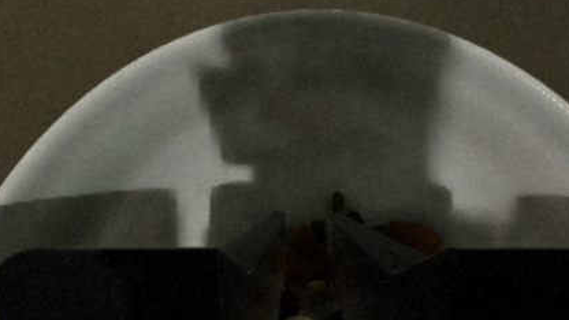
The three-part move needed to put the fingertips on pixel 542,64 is 134 mm right, 63 mm up and 68 mm forward.
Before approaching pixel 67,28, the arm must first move 136 mm left and 85 mm up.
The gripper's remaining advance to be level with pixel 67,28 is 81 mm.
